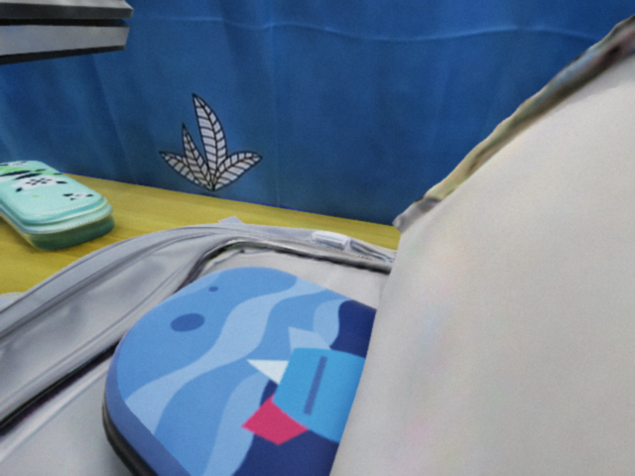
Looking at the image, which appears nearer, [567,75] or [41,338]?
[567,75]

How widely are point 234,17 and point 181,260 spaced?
280 mm

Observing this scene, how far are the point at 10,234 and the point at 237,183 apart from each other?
0.823ft

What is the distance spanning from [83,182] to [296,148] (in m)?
0.35

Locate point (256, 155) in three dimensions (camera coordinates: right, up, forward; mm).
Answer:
(-83, 113, 374)

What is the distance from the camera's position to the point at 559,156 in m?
0.07

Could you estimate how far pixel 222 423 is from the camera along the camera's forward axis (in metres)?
0.09

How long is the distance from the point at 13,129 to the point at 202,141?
33.4 centimetres

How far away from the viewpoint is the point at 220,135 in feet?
1.22

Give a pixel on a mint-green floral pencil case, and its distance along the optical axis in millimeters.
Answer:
[58, 201], 281 millimeters

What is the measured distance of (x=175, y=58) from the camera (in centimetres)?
33.6

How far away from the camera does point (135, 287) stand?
179 millimetres

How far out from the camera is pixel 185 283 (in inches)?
7.73

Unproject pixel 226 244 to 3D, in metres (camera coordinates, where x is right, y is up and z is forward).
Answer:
(-0.072, -0.005, 0.218)

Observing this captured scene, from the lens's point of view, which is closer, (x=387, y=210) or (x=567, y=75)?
(x=567, y=75)

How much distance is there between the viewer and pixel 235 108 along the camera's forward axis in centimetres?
35.3

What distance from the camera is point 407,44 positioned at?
284 mm

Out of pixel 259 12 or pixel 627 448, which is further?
pixel 259 12
